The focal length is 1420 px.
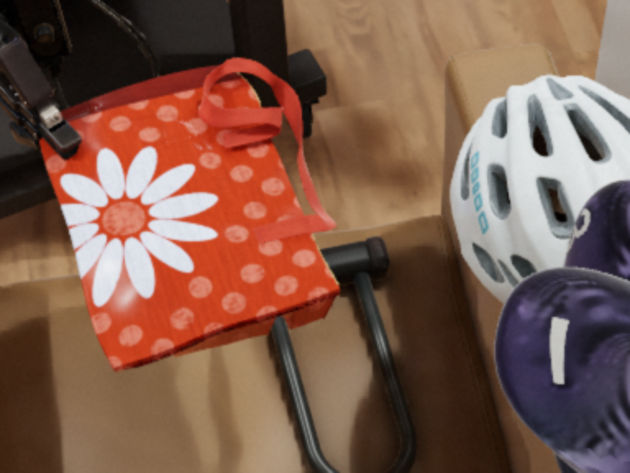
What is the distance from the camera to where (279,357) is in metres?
1.45

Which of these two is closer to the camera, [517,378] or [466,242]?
[517,378]

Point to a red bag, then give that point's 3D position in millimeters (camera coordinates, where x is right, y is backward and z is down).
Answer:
(158,253), at (-133, -1199, 15)

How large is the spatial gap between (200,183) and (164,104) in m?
0.10

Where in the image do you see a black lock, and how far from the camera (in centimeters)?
(353, 258), 149.4 centimeters

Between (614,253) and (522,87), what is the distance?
448 mm

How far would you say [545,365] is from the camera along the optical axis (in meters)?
0.75

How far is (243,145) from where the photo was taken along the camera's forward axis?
1282 millimetres

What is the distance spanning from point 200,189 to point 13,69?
19.9cm

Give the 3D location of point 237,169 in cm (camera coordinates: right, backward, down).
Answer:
(-7.0, -126.4, -5.9)

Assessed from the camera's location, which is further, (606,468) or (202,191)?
(202,191)

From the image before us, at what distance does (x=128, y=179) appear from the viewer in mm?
1250

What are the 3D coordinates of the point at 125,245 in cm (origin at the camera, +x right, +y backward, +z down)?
(-16.2, -120.6, 0.8)

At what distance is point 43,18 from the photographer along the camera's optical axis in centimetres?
138.4

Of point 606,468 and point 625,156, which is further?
point 625,156

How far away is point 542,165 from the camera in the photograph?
1174 millimetres

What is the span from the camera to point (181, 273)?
1.19 m

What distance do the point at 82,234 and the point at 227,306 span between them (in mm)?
151

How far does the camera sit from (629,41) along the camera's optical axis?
1572mm
